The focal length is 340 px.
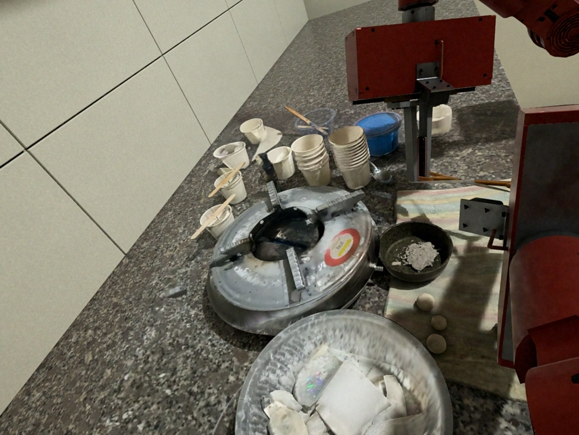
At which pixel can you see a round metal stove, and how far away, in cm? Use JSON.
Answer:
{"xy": [295, 237], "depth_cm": 43.8}

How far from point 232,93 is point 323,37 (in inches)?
22.90

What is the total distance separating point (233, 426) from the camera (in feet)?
1.126

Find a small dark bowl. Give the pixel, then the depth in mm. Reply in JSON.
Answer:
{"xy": [401, 237], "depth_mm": 442}

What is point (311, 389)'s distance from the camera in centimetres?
30.8

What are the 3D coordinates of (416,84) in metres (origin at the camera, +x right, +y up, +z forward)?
(0.146, 0.152, 0.385)

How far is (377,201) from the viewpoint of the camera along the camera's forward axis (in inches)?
20.62

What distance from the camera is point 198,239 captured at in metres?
0.605

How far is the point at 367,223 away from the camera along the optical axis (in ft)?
1.335

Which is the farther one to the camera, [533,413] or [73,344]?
[73,344]

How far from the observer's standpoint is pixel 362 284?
38.2cm

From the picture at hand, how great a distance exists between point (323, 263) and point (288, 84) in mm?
840

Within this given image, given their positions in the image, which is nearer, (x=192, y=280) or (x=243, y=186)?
(x=192, y=280)

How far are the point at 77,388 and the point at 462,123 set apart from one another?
73.1cm

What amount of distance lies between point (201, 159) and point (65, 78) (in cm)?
34.7

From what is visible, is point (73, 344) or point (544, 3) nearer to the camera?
point (544, 3)

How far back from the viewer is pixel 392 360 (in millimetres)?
309

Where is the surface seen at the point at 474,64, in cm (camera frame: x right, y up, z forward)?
(21.4, 17.7, 38.7)

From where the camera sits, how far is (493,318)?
0.332 metres
